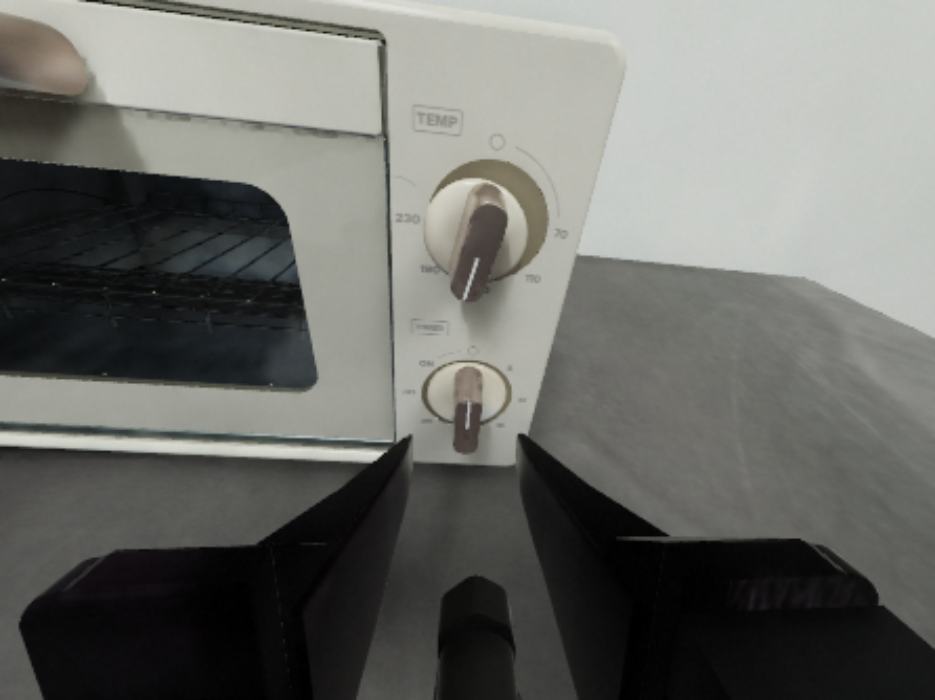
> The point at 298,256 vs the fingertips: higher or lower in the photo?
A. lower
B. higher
B.
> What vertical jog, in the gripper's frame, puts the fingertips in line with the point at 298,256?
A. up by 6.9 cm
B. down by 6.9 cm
A.
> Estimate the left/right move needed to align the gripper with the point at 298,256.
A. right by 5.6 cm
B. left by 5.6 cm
B.
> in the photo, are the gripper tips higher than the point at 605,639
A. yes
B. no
A.
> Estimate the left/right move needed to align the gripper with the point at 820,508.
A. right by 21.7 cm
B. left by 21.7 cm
A.
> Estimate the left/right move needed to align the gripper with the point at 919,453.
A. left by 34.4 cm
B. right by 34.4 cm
B.
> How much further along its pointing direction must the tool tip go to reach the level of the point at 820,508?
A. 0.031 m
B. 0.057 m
B.
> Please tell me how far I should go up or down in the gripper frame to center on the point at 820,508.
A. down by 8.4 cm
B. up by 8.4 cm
A.
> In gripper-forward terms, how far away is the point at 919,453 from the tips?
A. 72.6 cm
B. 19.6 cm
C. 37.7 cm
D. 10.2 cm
D.
